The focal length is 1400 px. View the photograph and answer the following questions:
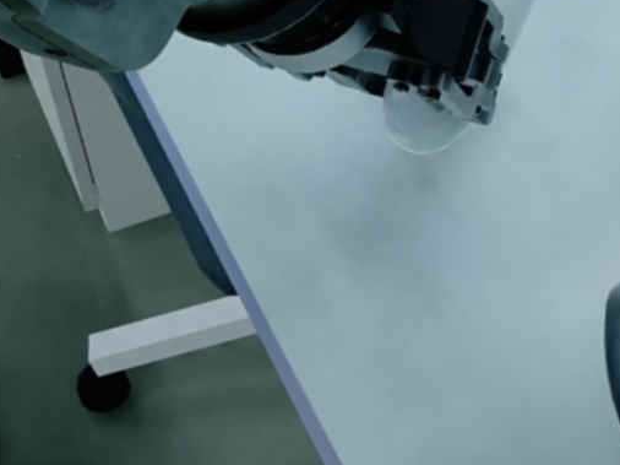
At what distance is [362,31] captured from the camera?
405 millimetres

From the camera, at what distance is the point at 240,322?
138.0 centimetres

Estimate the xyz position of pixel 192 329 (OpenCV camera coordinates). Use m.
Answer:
(-0.115, 0.095, 1.386)

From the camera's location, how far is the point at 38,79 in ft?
5.392

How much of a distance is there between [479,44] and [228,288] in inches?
22.13

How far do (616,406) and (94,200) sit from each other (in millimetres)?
1285

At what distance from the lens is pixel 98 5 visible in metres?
0.305

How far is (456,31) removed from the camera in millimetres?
424

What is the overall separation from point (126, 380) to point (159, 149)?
17.25 inches

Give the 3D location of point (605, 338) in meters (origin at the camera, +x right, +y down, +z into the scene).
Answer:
(0.084, 0.030, 0.396)

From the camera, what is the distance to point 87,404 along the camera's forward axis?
1.434 metres

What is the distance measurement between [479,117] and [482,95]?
0.036 meters

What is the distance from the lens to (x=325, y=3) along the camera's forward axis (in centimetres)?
38.1

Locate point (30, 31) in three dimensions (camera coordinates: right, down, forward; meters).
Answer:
(-0.058, -0.042, 0.294)

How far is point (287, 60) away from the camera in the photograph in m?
0.409

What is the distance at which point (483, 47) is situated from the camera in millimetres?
461
